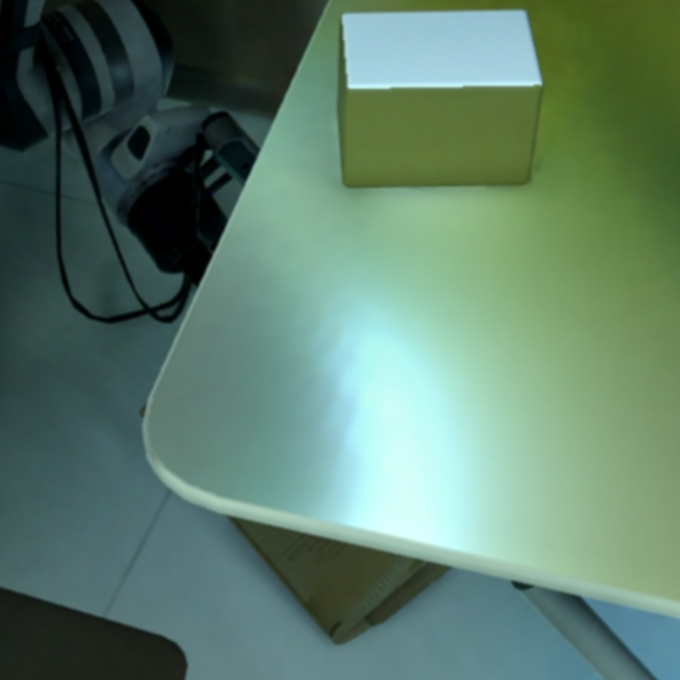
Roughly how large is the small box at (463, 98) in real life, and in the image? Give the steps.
Real size ≈ 10.5 cm
Edges: (336, 100), (541, 97)
Size in the image = √((541 − 336)² + (100 − 97)²) = 205 px
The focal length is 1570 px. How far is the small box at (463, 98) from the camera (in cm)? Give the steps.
Depth = focal length × real size / size in the image = 1570 × 10.5 / 205 = 80.4 cm
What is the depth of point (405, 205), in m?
0.828
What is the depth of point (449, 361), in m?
0.750
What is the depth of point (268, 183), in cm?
84.4
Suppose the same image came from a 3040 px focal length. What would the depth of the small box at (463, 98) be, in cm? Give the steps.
Depth = focal length × real size / size in the image = 3040 × 10.5 / 205 = 155.7 cm
